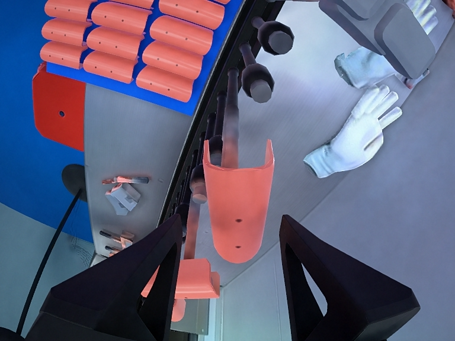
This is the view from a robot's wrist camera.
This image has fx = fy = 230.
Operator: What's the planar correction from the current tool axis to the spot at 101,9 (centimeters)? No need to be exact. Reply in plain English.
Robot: Move 16 centimeters left and 15 centimeters up.
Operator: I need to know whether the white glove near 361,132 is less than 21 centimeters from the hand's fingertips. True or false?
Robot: false
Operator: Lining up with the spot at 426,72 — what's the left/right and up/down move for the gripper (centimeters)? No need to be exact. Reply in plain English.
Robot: 31 centimeters right and 10 centimeters up, roughly.
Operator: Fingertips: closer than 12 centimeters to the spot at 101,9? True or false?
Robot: false
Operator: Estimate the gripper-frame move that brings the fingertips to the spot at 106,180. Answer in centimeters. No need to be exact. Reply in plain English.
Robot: You'd move 26 centimeters left, 15 centimeters down and 28 centimeters forward.
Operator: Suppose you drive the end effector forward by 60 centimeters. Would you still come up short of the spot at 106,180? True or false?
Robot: false
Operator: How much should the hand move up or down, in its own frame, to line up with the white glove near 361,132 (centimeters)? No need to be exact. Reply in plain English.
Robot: Shift 2 centimeters down.
